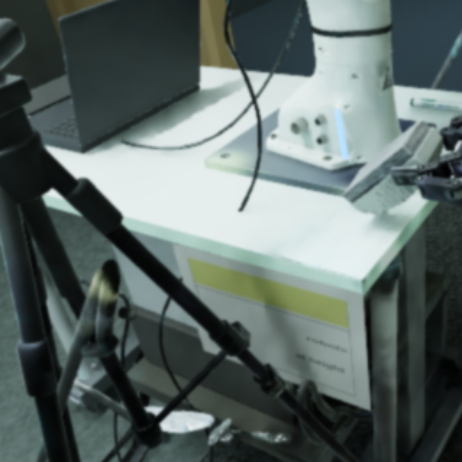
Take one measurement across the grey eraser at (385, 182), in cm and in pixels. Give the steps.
Physical size ~ 14.3 cm
Opposite edges: (355, 208), (441, 135)
Apparent size = sqrt((441 - 355)**2 + (208 - 135)**2) = 113 px
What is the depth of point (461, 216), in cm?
208.6
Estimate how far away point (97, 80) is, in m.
1.033
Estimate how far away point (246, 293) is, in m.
0.829
